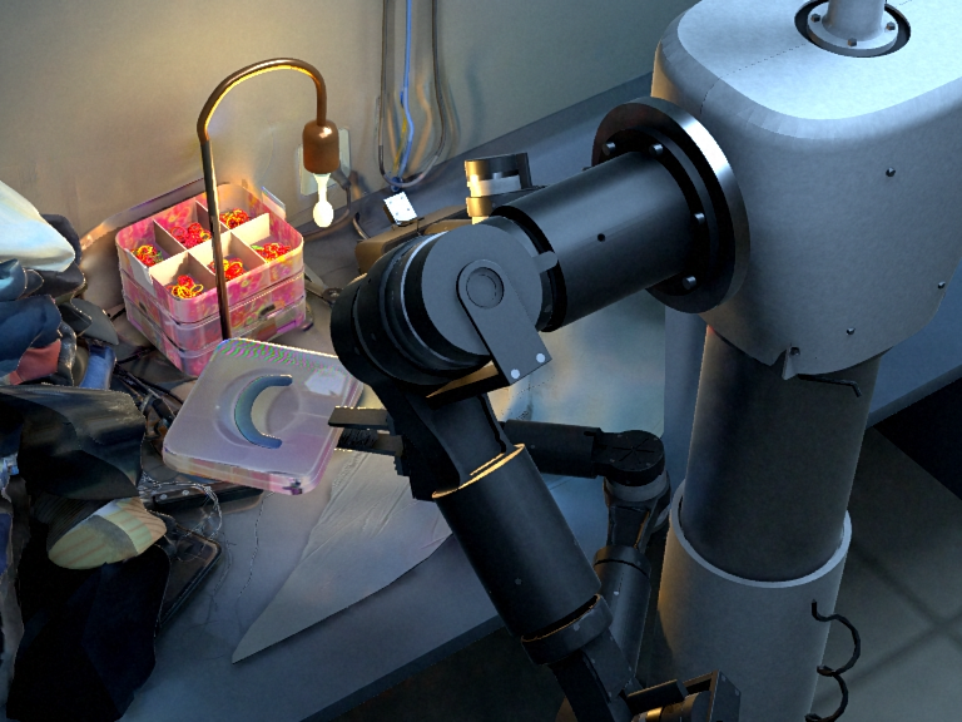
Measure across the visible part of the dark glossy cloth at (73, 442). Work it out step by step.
True span ≈ 12.0 cm
Edge pixels: (20, 438), (141, 447)
Span in pixels = sqrt((141 - 20)^2 + (447 - 438)^2) = 121 px
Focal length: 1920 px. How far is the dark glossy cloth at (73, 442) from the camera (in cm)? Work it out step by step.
Distance = focal length * true span / span in pixels = 1920 * 12.0 / 121 = 190.4 cm
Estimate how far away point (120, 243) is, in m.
2.185
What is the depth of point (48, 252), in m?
1.908
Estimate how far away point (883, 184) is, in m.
1.474
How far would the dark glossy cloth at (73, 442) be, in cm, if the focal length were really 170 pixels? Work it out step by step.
Distance = focal length * true span / span in pixels = 170 * 12.0 / 121 = 16.9 cm
